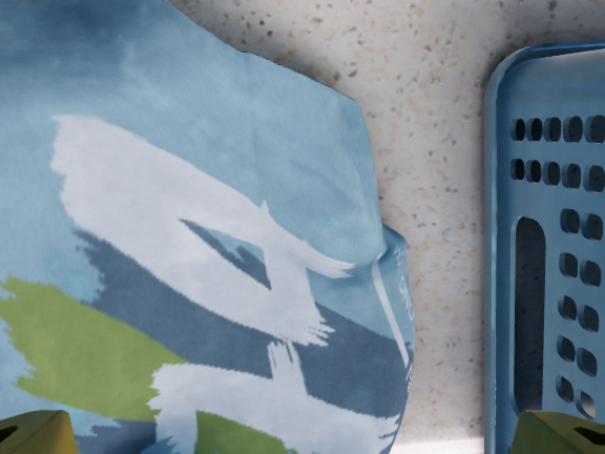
Find how much deeper the spot at pixel (356, 107) is than the spot at pixel (62, 93) in this image.

40 mm

How far apart, point to point, are the spot at pixel (233, 183) and the spot at pixel (181, 119)?

27 mm

How far into the scene is the spot at pixel (233, 183), counting from the camera?

180 mm

In this picture, how far from the camera is the spot at pixel (99, 187)?

164 mm

The spot at pixel (138, 296) is less than 300 mm from camera, true?

yes

Measure the spot at pixel (62, 93) to the spot at pixel (138, 296), straight line.

69 mm

